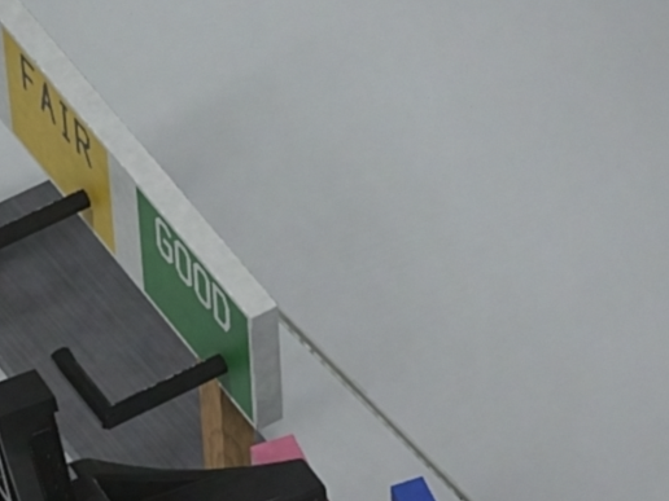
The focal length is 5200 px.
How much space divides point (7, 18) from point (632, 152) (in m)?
0.297

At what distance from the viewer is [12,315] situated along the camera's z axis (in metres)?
1.839

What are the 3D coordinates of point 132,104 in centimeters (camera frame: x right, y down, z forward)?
(-7.4, -5.4, 192.1)

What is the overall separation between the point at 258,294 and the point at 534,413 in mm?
227

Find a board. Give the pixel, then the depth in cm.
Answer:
[179,312], 166.2 cm

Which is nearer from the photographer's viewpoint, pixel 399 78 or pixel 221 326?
pixel 221 326

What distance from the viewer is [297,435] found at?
1.810m

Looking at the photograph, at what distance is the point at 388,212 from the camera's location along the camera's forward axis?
188.0 cm

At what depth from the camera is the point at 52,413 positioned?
1.524 m

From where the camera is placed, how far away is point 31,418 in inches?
59.61

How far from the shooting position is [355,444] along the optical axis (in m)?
1.806

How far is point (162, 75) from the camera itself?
193.0cm

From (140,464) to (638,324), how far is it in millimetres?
187

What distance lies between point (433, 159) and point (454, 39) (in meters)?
0.062

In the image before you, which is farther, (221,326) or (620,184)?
(620,184)

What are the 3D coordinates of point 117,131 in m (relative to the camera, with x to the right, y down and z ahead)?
(-0.069, -0.038, 1.660)

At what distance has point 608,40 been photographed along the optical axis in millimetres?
1936
